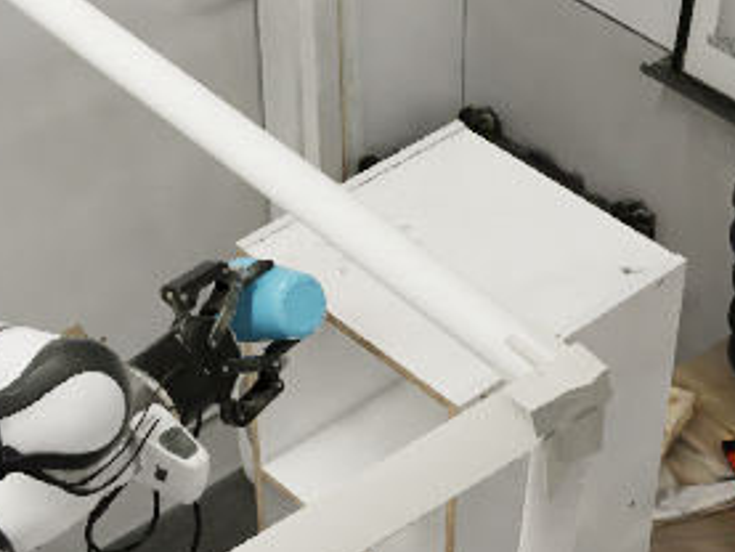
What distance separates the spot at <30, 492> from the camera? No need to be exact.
147cm
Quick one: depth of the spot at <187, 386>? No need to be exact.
157cm
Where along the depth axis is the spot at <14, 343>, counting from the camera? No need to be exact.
144cm
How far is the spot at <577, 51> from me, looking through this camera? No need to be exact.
314cm
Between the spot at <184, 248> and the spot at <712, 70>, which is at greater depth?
the spot at <184, 248>
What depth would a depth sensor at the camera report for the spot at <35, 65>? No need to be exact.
294cm
